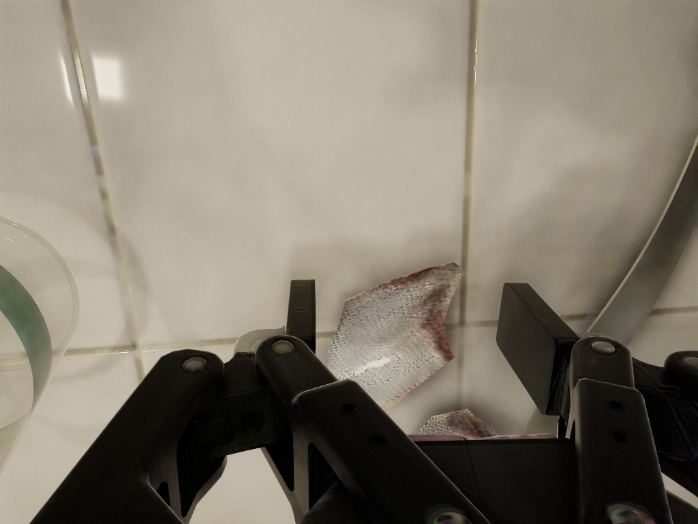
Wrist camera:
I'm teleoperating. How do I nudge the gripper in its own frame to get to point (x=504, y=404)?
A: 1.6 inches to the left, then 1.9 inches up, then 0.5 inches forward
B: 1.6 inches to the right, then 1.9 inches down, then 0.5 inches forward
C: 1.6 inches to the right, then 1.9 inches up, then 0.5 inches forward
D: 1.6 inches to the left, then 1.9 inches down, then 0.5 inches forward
B
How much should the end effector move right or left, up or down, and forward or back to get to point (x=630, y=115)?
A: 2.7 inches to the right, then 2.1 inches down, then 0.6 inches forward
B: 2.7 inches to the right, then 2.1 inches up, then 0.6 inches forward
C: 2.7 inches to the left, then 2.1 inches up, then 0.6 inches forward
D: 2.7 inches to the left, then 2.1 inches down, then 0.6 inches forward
B
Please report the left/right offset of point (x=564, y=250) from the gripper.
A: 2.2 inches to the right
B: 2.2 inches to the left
A
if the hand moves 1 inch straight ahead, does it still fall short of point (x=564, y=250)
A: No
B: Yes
A
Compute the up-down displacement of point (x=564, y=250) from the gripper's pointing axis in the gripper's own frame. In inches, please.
0.4 inches up
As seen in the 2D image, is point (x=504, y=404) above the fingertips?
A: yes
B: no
B
